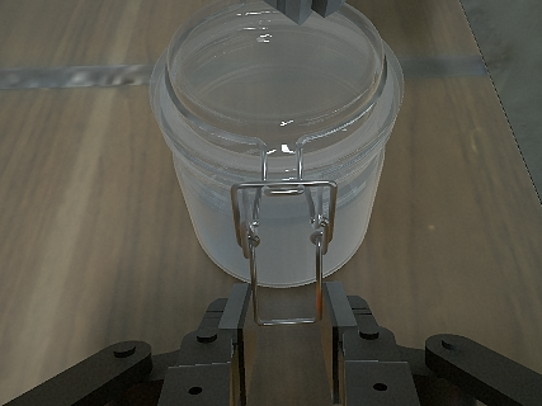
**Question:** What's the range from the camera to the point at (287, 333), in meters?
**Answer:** 0.18 meters.

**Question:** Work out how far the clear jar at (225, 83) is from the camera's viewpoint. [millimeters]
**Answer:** 131 millimeters.

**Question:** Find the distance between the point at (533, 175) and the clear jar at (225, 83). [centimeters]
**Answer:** 73 centimeters.

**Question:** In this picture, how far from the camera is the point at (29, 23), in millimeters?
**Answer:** 302 millimeters.

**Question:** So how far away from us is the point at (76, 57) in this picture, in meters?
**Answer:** 0.28 meters.

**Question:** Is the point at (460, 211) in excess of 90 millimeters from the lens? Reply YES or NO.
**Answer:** YES.

